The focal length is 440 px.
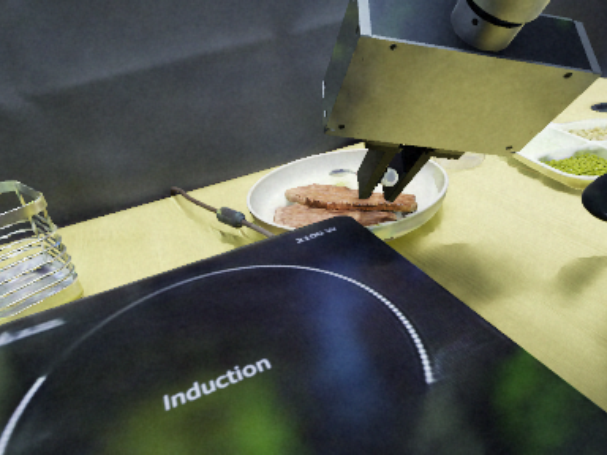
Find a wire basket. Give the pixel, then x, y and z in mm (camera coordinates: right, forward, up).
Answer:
(27, 277), at (-274, 437, -50)

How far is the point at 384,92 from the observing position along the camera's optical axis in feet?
0.862

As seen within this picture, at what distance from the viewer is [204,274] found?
319 mm

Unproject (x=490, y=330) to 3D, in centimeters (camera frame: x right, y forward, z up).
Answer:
(9.7, 23.1, -5.4)

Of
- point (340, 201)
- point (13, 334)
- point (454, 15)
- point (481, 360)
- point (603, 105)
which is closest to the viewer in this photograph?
point (481, 360)

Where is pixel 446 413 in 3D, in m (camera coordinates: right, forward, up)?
(0.062, 0.192, -0.080)

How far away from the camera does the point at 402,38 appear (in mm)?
231

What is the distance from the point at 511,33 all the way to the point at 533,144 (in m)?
0.392

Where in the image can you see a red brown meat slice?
[312, 199]

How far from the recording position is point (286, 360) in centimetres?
23.2

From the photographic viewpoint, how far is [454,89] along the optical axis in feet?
0.855

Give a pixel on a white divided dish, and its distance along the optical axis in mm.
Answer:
[563, 141], 554 mm

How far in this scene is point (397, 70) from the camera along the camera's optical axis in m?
0.247

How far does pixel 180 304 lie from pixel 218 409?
97 millimetres

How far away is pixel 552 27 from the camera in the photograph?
0.261m

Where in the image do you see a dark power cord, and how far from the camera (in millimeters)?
(231,217), 441 millimeters

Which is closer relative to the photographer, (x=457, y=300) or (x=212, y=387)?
(x=212, y=387)

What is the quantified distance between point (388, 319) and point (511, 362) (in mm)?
65

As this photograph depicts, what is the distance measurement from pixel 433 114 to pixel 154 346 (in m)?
0.221

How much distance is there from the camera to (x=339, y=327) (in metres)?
0.249

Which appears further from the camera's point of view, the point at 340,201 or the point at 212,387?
the point at 340,201
